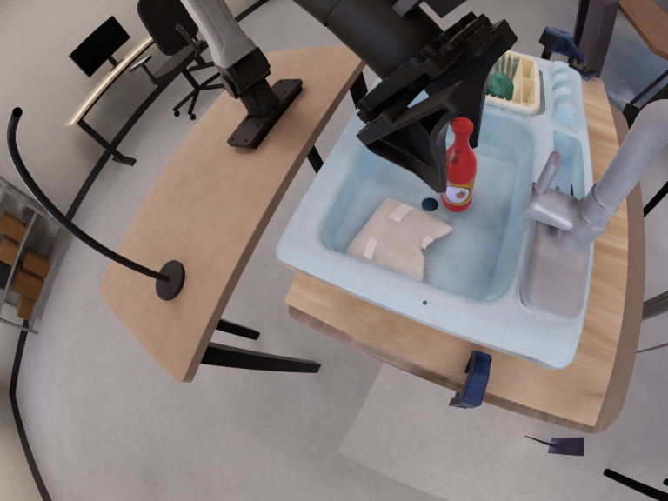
Roughly how far is the spot at pixel <136, 282> from the gray faucet knob at <550, 199> in the actual scene? approximately 62.2 cm
From where the camera stands, is the red bottle at <465, 159> or the gray faucet knob at <550, 199> closer? the gray faucet knob
For this image, determine the depth of the yellow dish rack at <528, 88>. approximately 25.6 cm
